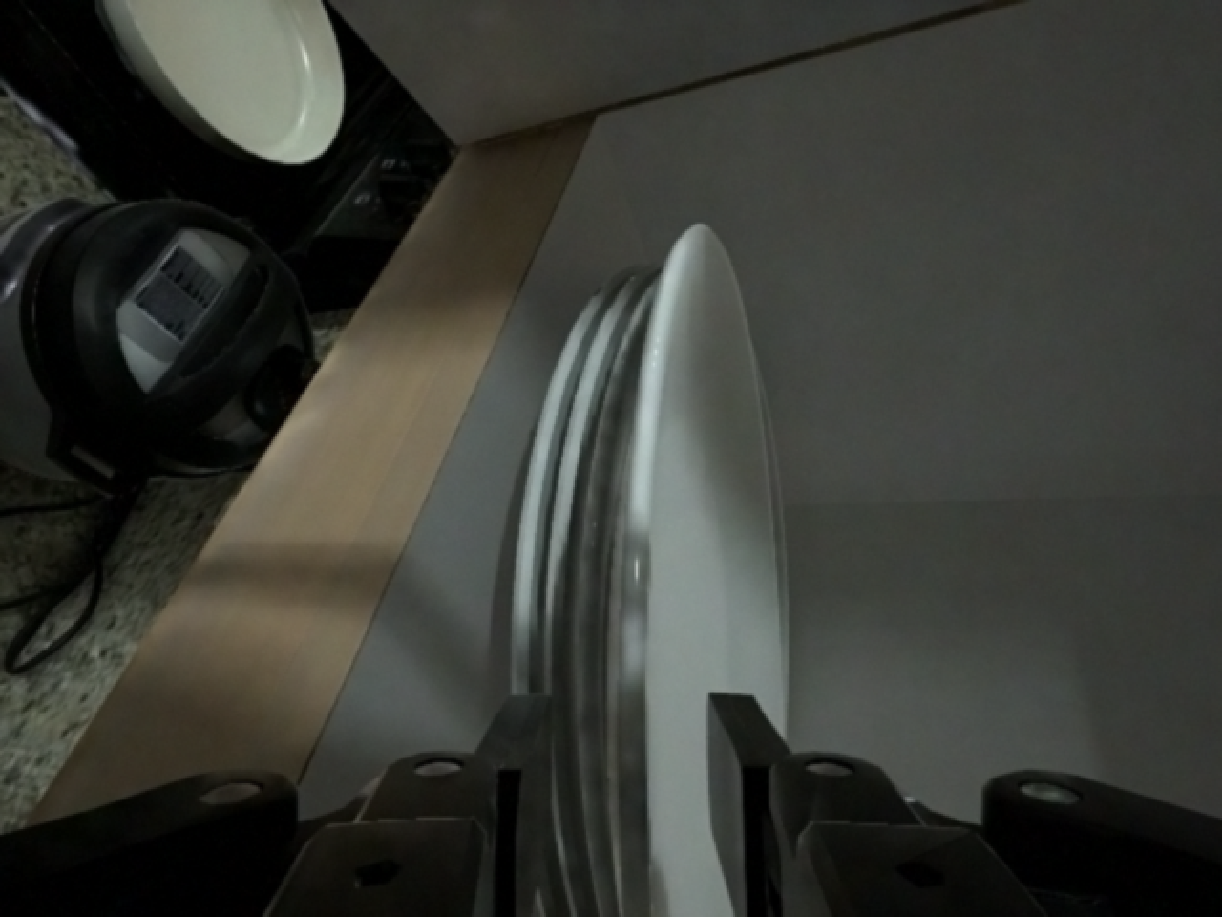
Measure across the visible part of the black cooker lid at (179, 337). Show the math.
Physical size: about 21.7 cm
Edge pixels: (134, 202), (223, 469)
Apparent size = sqrt((223 - 134)^2 + (469 - 202)^2) = 281 px
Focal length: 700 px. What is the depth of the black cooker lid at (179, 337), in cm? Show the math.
Distance from the camera = focal length * physical size / apparent size = 700 * 21.7 / 281 = 54.1 cm
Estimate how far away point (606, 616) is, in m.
0.160
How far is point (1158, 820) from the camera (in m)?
0.059
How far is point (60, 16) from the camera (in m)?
0.644
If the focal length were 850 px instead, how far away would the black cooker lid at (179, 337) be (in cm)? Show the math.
Distance from the camera = focal length * physical size / apparent size = 850 * 21.7 / 281 = 65.6 cm
